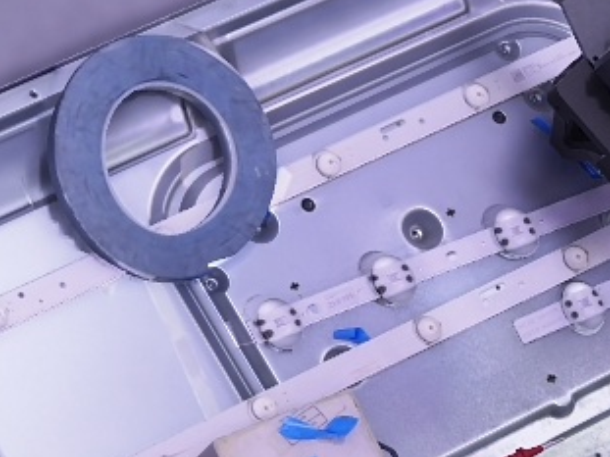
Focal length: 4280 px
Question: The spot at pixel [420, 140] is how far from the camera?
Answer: 2.37 metres

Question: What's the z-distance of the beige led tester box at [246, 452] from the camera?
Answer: 2.22 metres

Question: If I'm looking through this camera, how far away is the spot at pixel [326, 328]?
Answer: 2.30 metres

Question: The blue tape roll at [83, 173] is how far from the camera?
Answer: 2.26 metres

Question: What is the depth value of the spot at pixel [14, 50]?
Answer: 2.24 metres

